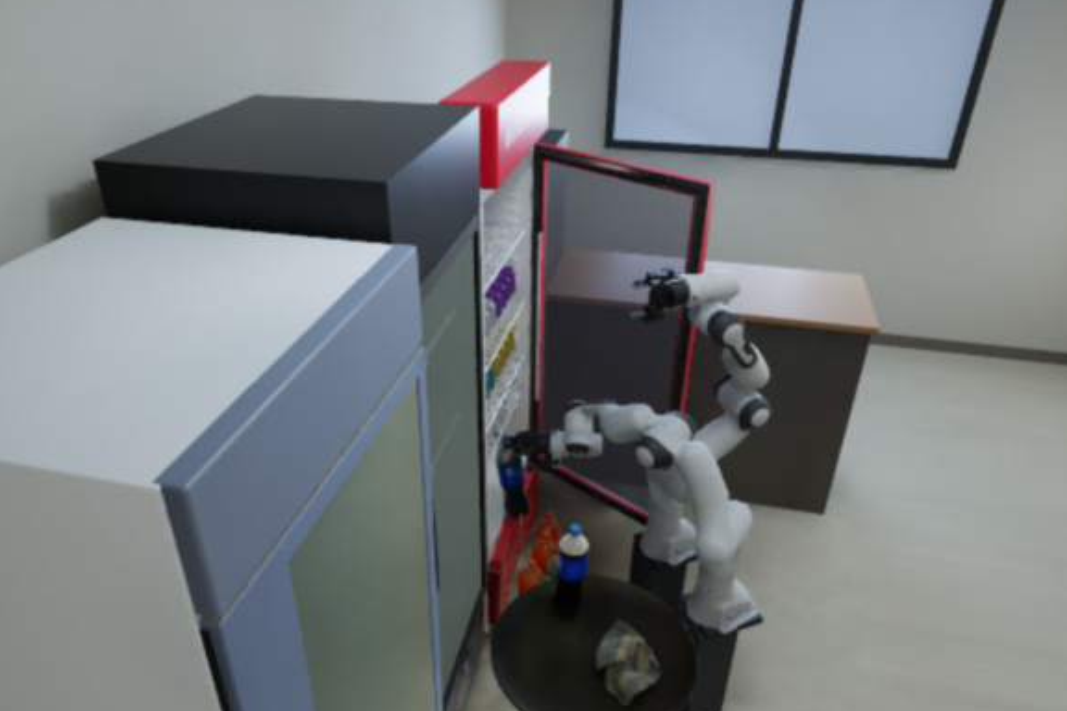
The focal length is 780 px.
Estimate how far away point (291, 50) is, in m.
2.327
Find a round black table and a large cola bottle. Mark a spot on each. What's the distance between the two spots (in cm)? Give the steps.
Round black table: pixel (545, 641), depth ≈ 217.4 cm
Large cola bottle: pixel (514, 484), depth ≈ 280.9 cm
Difference across the image ≈ 35.0 cm
Depth difference = 280.9 - 217.4 = 63.5 cm
Distance = √(difference across the image² + depth difference²) = √(35.0² + 63.5²) = 72.5 cm
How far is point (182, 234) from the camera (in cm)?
141.5
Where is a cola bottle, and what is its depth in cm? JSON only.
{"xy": [573, 582], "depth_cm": 215.5}
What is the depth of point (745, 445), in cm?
348.8
